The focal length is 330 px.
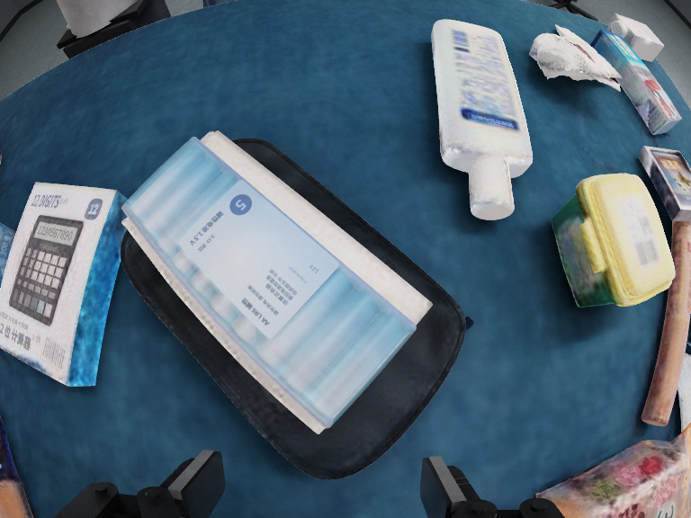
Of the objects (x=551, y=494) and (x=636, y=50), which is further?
(x=636, y=50)

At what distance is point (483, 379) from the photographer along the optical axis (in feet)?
0.636

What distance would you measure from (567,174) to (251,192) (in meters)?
0.261

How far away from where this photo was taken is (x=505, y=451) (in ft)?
0.585

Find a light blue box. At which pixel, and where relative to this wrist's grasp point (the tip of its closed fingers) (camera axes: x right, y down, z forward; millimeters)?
[268,255], offset (-21, -93, 10)

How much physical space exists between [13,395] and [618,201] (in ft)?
1.683

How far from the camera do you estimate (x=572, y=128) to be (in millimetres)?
258

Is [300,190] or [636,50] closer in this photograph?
[300,190]

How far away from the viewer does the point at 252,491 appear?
17.1 cm

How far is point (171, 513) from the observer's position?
6.8 cm

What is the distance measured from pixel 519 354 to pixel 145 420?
0.261 metres

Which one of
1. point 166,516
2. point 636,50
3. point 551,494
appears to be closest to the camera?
point 166,516

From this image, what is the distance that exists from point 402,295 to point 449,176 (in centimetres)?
13.2

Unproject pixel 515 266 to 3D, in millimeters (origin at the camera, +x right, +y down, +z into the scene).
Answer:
(121, 5, 216)

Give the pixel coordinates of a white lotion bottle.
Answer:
(480,91)

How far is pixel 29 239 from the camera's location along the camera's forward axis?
18.8cm

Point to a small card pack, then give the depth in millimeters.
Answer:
(663, 176), 213 millimeters

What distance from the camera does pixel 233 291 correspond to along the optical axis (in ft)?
0.423

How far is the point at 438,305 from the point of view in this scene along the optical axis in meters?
0.169

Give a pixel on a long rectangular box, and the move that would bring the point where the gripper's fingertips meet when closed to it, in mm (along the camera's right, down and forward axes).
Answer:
[651,111], offset (387, -272, 131)

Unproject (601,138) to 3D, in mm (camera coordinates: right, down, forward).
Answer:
(266, -125, 257)
